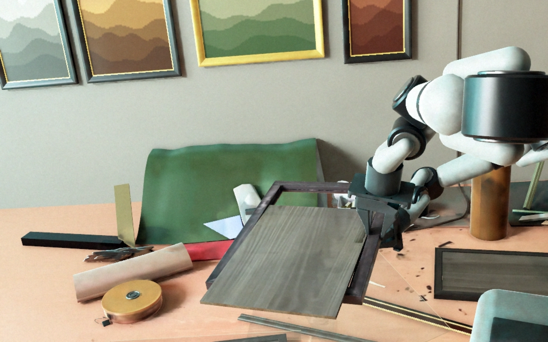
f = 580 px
Looking at the long black bar at <59, 241> and the gold round disc at <126, 301>, the camera sits closer to the gold round disc.
The picture puts the spot at <63, 149> at a depth of 2.3 metres.
The wood grain backing board at <319, 249> appears at a camera distance of 1.0 metres.
The spot at <477, 158> lies at roughly 1.3 metres from the camera.
The estimated depth of the dark grey thin strip at <288, 326> from the camera is 1.5 metres.
As for the spot at <82, 340> and the beige cardboard roll at <178, 263>, the farther away is the beige cardboard roll at <178, 263>.
Relative to the camera, the spot at <227, 63> sits at a depth of 2.1 metres.
Seen from the camera, the spot at <372, 47> lies at a depth of 2.1 metres.
